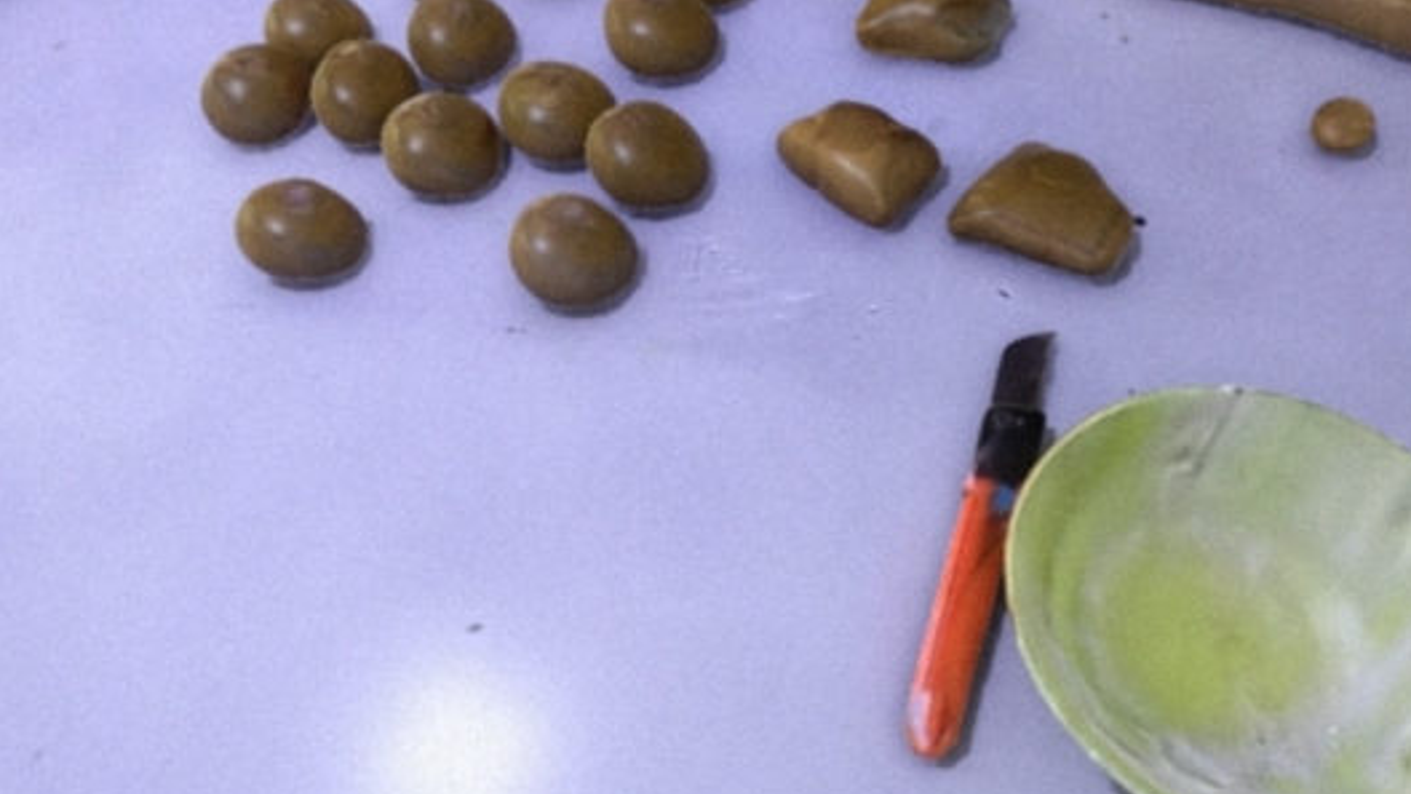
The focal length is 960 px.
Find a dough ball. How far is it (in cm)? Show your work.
Pixel: (573, 271)
Edge pixels: (525, 206), (615, 296)
Apparent span = sqrt((615 - 525)**2 + (296 - 206)**2) = 127 px
Physical span ~ 6.1 cm
Distance from the camera = focal length * physical span / apparent span = 960 * 6.1 / 127 = 46.1 cm
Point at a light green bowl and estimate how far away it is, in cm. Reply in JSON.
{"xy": [1321, 557], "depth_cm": 35.2}
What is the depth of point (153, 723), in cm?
39.3
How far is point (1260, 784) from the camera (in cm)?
31.7
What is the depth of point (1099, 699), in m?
0.336
